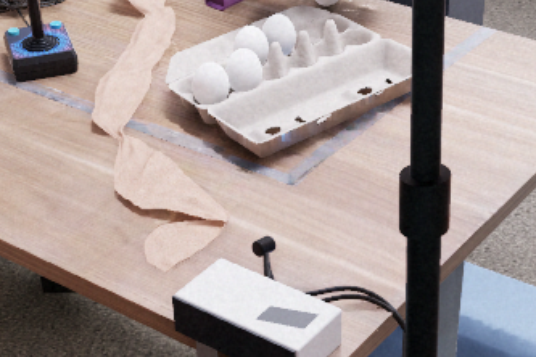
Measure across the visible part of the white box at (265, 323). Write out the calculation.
True size ≈ 14.9 cm
Edges: (185, 285), (329, 353)
Apparent size = √((329 - 185)² + (353 - 285)²) = 159 px
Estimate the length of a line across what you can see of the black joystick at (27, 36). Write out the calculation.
True size ≈ 8.5 cm
Edges: (5, 43), (64, 26)
Apparent size = √((64 - 5)² + (43 - 26)²) = 61 px
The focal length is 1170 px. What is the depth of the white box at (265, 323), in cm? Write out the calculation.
Depth = focal length · true size / apparent size = 1170 · 14.9 / 159 = 109.6 cm
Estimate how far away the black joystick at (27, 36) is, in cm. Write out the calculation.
Depth = focal length · true size / apparent size = 1170 · 8.5 / 61 = 163.0 cm
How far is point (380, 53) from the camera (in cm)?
149.1
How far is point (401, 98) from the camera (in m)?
1.440
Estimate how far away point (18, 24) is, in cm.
164.1
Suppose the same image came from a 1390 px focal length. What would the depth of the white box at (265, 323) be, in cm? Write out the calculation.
Depth = focal length · true size / apparent size = 1390 · 14.9 / 159 = 130.3 cm
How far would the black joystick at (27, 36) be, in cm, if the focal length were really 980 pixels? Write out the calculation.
Depth = focal length · true size / apparent size = 980 · 8.5 / 61 = 136.6 cm
